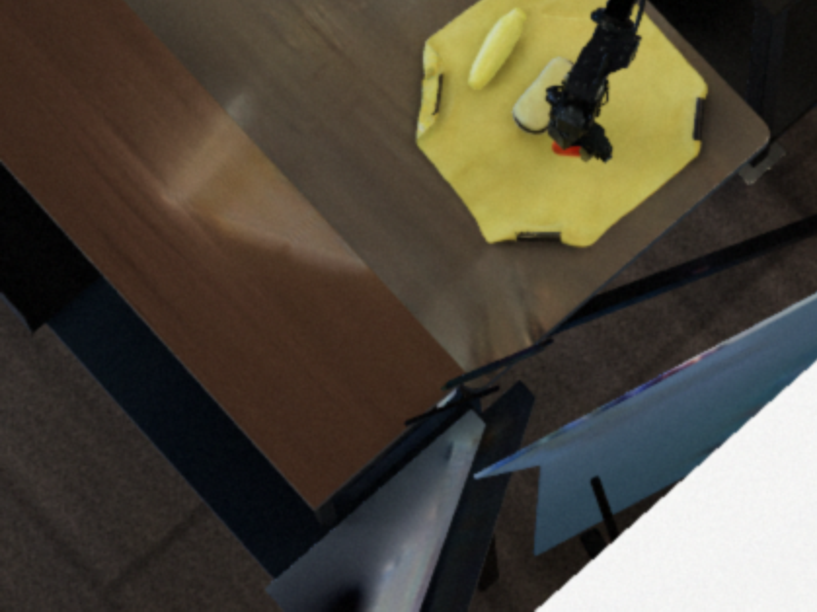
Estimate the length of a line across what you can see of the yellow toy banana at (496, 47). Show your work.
Actual size ≈ 10.5 cm
Endpoints: (473, 88), (519, 8)
Size in the image = √((519 - 473)² + (88 - 8)²) = 92 px
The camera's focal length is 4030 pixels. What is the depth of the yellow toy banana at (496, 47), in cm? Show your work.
Distance = focal length × actual size / size in the image = 4030 × 10.5 / 92 = 459.9 cm
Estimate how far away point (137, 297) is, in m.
4.34
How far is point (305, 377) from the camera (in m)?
4.31
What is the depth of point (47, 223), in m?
4.50
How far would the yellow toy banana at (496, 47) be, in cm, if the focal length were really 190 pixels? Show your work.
Distance = focal length × actual size / size in the image = 190 × 10.5 / 92 = 21.7 cm
